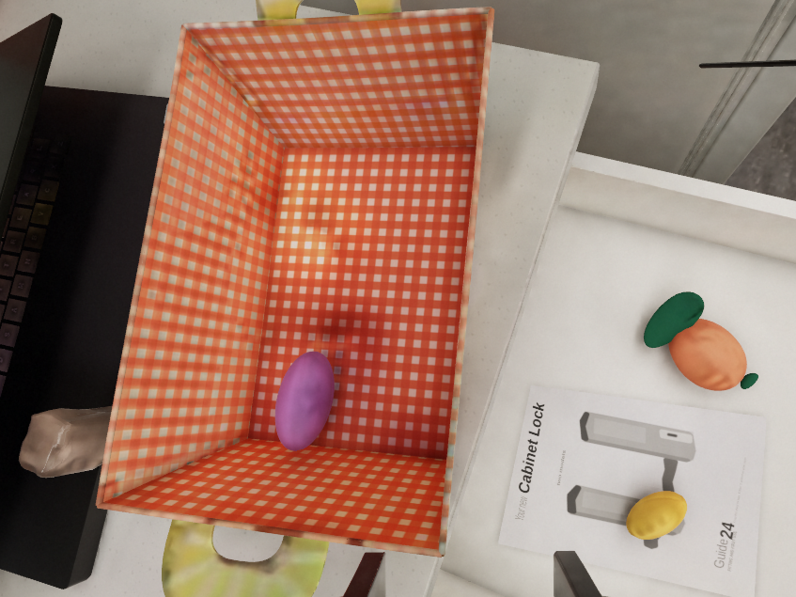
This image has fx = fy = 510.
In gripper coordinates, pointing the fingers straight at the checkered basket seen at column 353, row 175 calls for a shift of 3.1in left and 8.0in up.
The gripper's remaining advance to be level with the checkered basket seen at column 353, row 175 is 7.1in.
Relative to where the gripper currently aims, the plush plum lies 3.8in left and 2.2in up.
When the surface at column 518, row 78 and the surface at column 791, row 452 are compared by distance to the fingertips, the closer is the surface at column 518, row 78.
